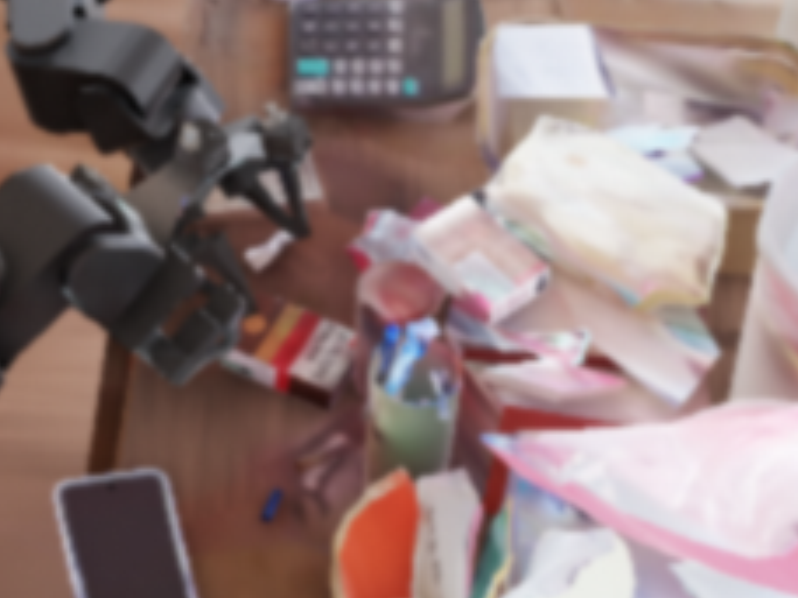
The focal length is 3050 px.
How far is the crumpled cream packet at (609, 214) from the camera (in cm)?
223.8
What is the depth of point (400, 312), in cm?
210.6
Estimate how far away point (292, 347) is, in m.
2.188
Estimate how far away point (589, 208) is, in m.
2.119
